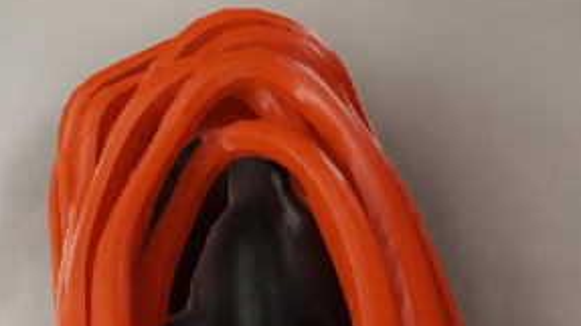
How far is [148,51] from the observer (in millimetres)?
171

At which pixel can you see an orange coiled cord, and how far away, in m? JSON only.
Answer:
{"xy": [324, 324], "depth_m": 0.136}

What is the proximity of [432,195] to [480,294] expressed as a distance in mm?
24

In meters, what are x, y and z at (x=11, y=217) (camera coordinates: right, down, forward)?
(-0.060, 0.012, 0.182)

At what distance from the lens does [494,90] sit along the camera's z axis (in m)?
0.204

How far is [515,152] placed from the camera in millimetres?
195

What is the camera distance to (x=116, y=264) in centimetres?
13.4

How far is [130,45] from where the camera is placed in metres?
0.206

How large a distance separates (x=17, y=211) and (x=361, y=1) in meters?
0.096

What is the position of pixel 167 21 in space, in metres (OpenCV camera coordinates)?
(-0.030, -0.034, 0.210)

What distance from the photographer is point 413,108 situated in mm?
200

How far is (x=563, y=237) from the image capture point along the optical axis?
0.186 m

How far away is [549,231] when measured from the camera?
0.186 meters
